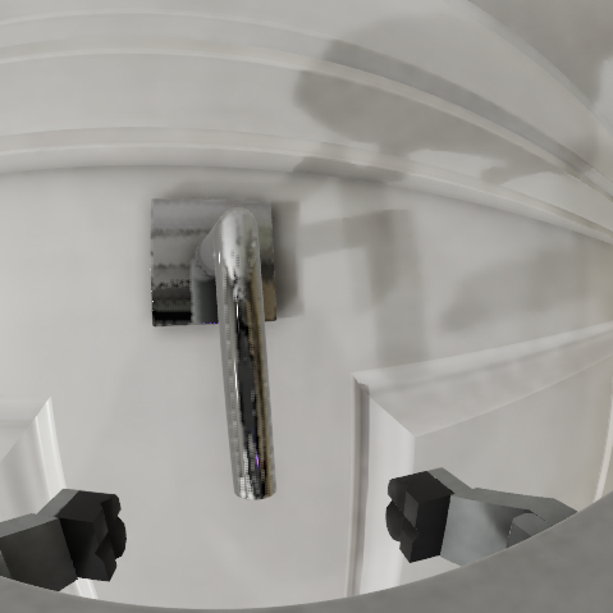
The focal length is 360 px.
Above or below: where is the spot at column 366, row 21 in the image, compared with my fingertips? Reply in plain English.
The spot at column 366, row 21 appears above the fingertips in the image.
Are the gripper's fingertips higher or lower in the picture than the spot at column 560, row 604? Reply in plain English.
In the picture, the gripper's fingertips appear higher than the spot at column 560, row 604.
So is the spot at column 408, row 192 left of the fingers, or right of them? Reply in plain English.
The spot at column 408, row 192 is positioned to the gripper's right.
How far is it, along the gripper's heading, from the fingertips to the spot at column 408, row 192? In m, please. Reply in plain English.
Only counting the approach direction, the spot at column 408, row 192 is forward of the fingertip plane by 0.147 m.
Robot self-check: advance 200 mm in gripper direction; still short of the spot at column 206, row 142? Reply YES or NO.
NO
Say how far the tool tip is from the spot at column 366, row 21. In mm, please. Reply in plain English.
Distance from the claw tips to the spot at column 366, row 21 is estimated at 191 mm.
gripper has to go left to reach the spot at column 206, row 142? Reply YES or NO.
YES
